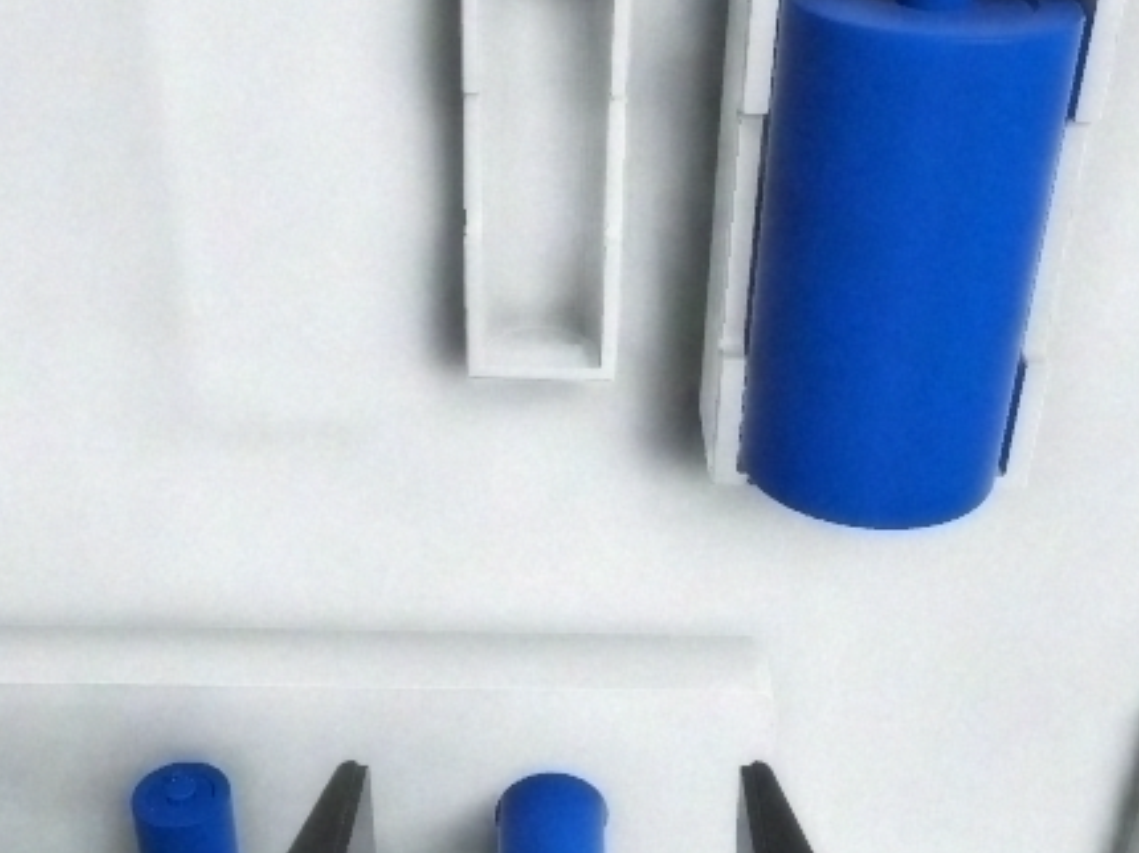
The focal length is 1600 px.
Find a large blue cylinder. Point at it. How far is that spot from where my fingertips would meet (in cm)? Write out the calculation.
Where the fingertips would meet: pixel (554, 811), depth ≈ 15.9 cm
Large blue cylinder: pixel (931, 86), depth ≈ 16.2 cm
Forward = object depth − fingertip depth = 16.2 − 15.9 = 0.3 cm
Right of the fingertips ≈ 3.8 cm
Down from the fingertips ≈ -7.3 cm
Total distance = √(forward² + right² + down²) = √(0.3² + 3.8² + (-7.3)²) = 8.2 cm
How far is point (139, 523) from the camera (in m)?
0.228
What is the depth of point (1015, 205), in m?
0.172
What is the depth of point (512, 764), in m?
0.235
